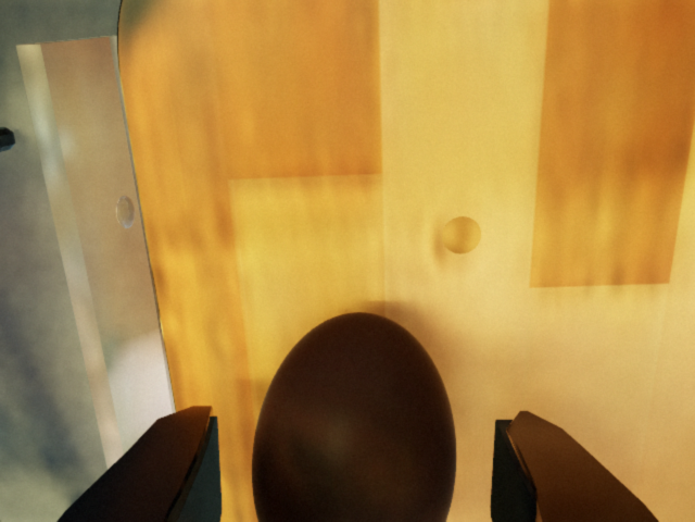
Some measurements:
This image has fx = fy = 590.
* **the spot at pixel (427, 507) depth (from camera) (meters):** 0.10
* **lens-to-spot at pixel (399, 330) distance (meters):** 0.11
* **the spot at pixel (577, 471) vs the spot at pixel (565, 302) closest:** spot at pixel (577, 471)
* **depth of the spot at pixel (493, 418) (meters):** 0.14
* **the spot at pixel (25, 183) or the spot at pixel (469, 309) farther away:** spot at pixel (25, 183)
